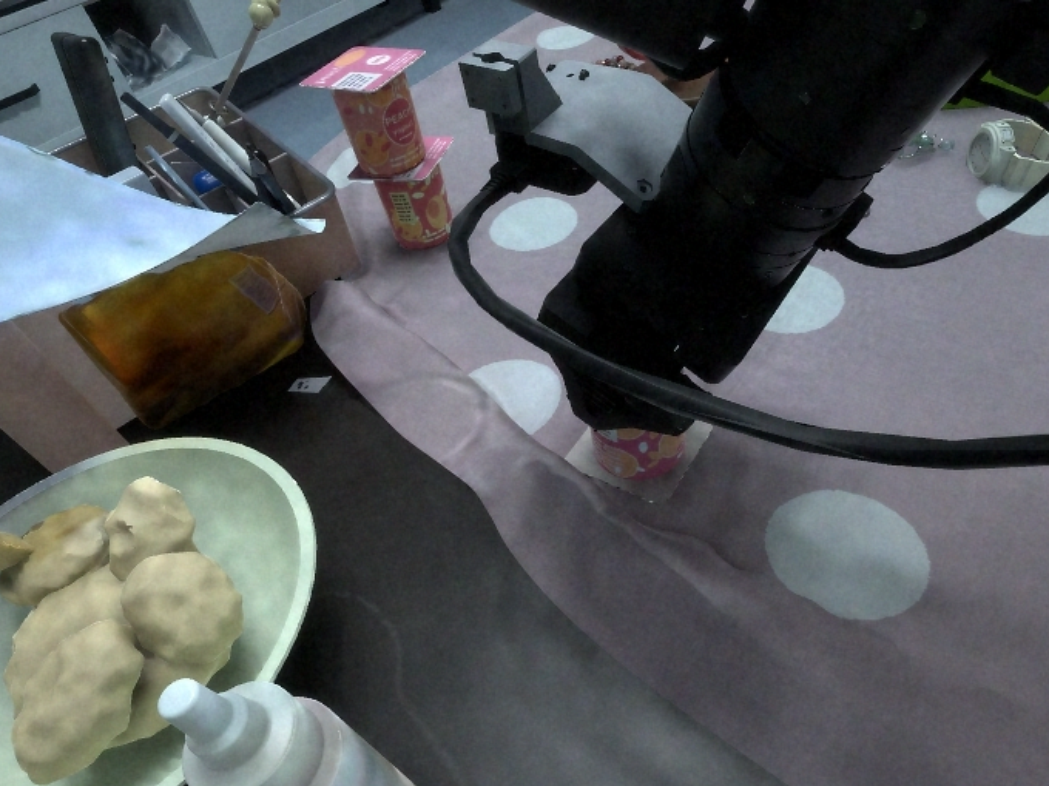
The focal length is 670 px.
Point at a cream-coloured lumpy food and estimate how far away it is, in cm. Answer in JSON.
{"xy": [168, 607], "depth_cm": 26.0}
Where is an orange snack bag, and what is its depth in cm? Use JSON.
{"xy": [218, 315], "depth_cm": 38.0}
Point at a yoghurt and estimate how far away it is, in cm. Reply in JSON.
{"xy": [391, 128], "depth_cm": 44.9}
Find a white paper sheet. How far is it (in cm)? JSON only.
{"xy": [48, 224], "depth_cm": 37.3}
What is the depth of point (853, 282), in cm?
43.9
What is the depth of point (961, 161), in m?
0.52
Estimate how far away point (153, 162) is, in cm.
48.1
